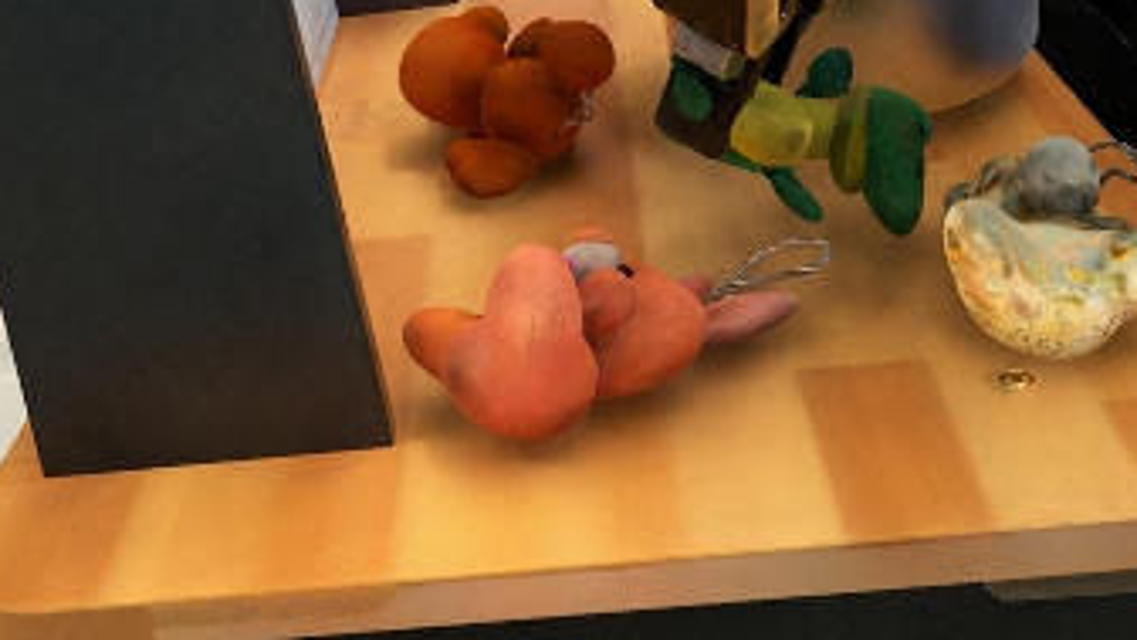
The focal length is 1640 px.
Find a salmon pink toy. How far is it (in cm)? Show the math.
Location: (539, 374)
Edges: (583, 227), (661, 382)
Size in the image = √((661 - 583)² + (382 - 227)²) = 174 px
Real size ≈ 3.9 cm
Depth = focal length · real size / size in the image = 1640 · 3.9 / 174 = 36.8 cm
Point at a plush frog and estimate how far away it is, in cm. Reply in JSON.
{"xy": [884, 130], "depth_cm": 41.2}
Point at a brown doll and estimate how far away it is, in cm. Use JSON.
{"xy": [505, 113], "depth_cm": 50.4}
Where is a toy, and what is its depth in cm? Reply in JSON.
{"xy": [1037, 204], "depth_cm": 38.4}
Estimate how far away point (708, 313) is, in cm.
38.6
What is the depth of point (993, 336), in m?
0.37
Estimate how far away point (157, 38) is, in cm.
34.5
